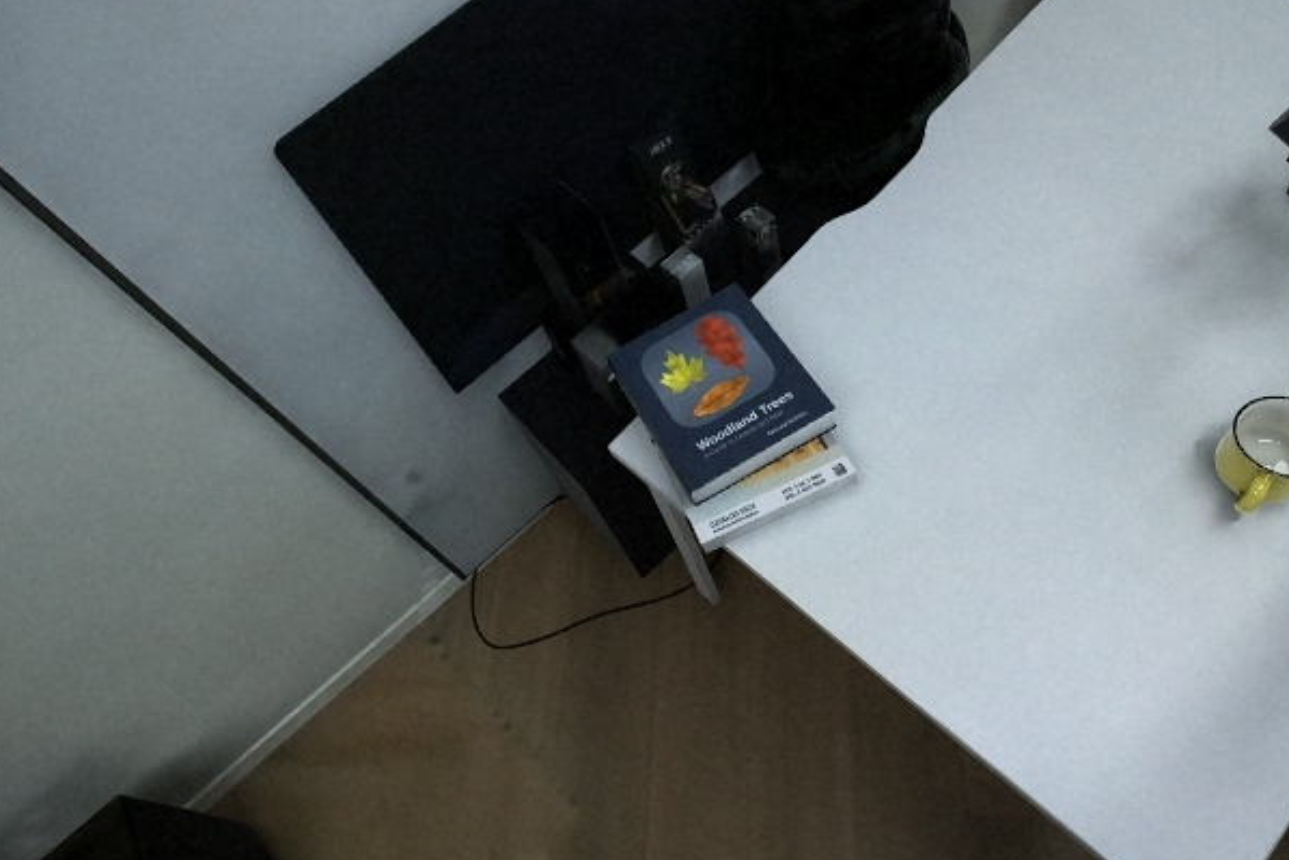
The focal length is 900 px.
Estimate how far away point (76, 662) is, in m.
1.381
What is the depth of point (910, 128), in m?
1.450
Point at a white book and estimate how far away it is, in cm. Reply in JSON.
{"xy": [798, 490], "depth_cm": 110.0}
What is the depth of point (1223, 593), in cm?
95.8
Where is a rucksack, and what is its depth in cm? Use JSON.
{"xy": [858, 52], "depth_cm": 135.7}
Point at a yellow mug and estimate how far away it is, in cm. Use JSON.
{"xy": [1274, 434], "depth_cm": 101.1}
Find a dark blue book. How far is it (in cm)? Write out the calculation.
Position in the image: (684, 395)
Edges: (678, 314), (769, 465)
Size in the image = √((769 - 678)² + (465 - 314)²) = 176 px
Actual size ≈ 24.0 cm
Distance = focal length × actual size / size in the image = 900 × 24.0 / 176 = 122.7 cm
